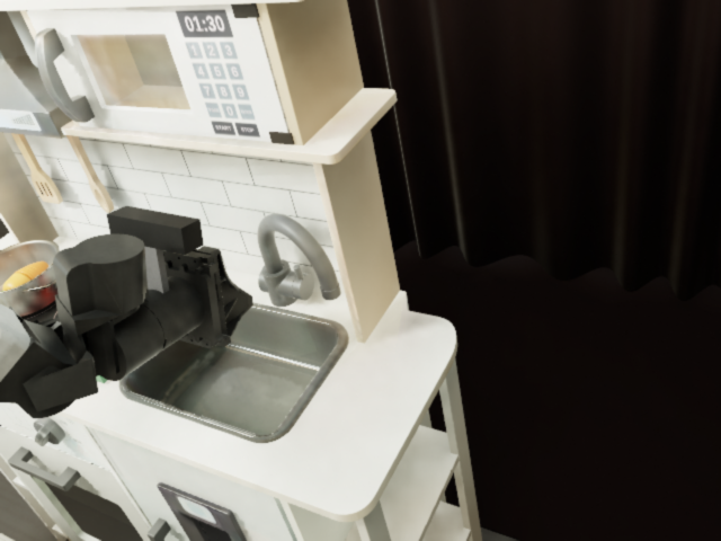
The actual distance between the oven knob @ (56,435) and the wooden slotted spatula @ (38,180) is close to 14.4 inches.
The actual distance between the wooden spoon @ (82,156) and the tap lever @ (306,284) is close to 13.4 inches.
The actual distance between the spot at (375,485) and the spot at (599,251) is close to 44.5 inches.
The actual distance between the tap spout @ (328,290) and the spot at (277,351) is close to 6.3 inches.
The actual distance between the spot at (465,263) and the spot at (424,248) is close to 4.4 inches.
